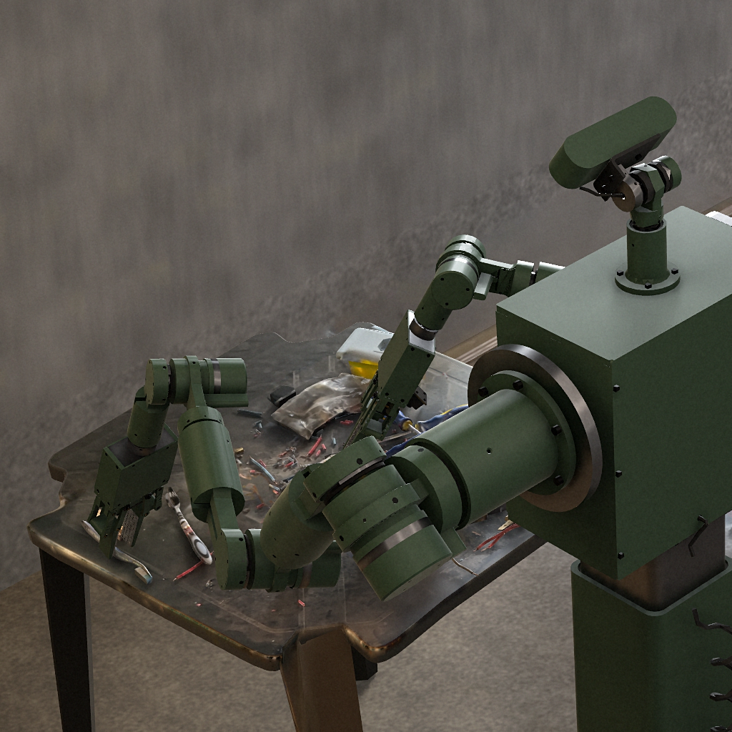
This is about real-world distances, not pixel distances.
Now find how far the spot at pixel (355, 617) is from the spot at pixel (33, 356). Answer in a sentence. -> From the spot at pixel (33, 356) to the spot at pixel (355, 617) it is 1.30 meters.
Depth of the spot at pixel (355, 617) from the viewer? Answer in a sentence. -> The spot at pixel (355, 617) is at a depth of 3.22 meters.
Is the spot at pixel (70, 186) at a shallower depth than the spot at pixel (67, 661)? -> no
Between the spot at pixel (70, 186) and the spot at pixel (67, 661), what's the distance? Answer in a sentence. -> The vector from the spot at pixel (70, 186) to the spot at pixel (67, 661) has a length of 0.97 meters.
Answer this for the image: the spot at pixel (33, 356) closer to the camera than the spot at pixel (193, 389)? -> no
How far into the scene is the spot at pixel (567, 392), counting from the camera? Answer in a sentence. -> The camera sees the spot at pixel (567, 392) at a depth of 2.65 meters.
